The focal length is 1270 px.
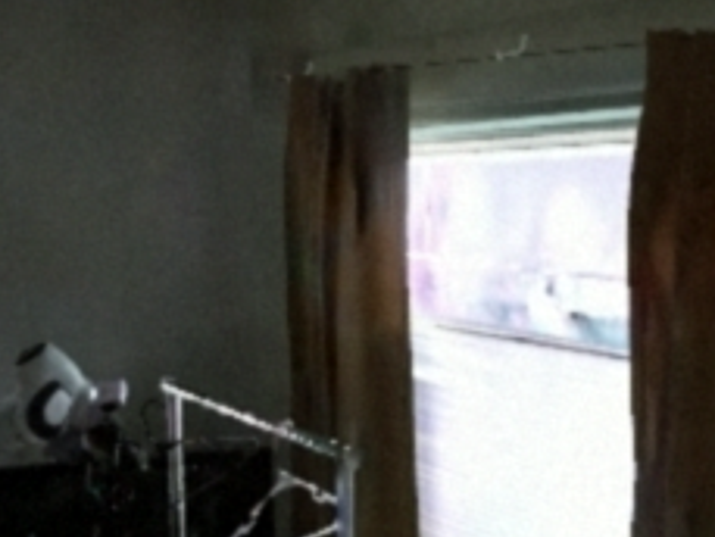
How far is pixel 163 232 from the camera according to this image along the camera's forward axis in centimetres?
416.1

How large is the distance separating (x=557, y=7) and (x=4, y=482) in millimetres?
2019

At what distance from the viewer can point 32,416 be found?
2233 mm

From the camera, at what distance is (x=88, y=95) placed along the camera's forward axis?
3998 millimetres

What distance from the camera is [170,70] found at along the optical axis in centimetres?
413.5

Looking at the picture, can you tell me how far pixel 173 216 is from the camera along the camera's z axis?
4175mm

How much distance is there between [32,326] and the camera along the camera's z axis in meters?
3.950

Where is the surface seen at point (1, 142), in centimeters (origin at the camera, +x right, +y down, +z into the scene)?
(-106.1, -37.5, 386.3)

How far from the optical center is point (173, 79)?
4.143m

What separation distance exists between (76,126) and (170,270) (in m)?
0.548

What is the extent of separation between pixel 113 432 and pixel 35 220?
1.694 m

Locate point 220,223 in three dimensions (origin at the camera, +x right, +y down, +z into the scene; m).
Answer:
(-0.457, -0.149, 4.266)

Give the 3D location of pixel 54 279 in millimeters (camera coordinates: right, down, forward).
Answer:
(-937, 36, 3977)

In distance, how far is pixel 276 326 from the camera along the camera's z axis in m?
4.251

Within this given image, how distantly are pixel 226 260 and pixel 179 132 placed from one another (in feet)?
1.481

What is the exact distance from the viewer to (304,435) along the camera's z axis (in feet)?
7.011
